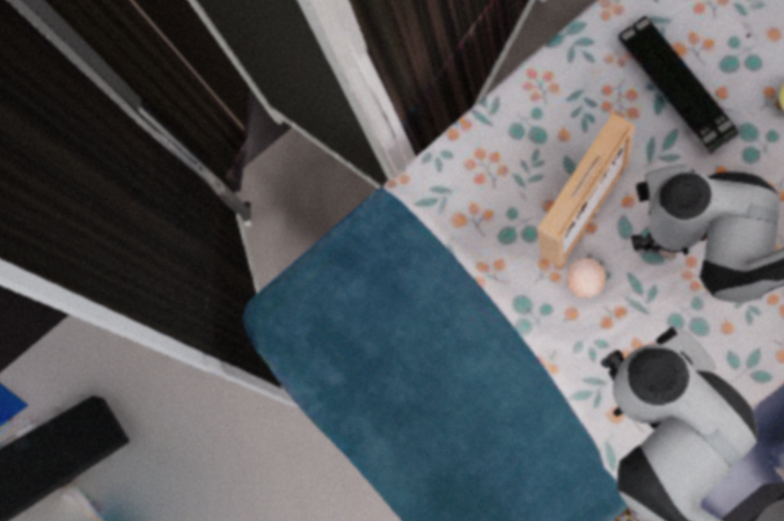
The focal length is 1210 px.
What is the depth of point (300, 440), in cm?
290.2
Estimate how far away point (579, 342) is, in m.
2.08
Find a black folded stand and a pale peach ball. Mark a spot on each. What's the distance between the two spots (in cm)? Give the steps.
Black folded stand: pixel (680, 77), depth ~ 208.4 cm
Pale peach ball: pixel (585, 271), depth ~ 203.5 cm
Gap in the image plane ~ 37.7 cm
Depth gap = 208.4 - 203.5 = 4.9 cm
Total distance = sqrt(gap in the image plane**2 + depth gap**2) = sqrt(37.7**2 + 4.9**2) = 38.0 cm
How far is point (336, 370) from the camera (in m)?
2.16
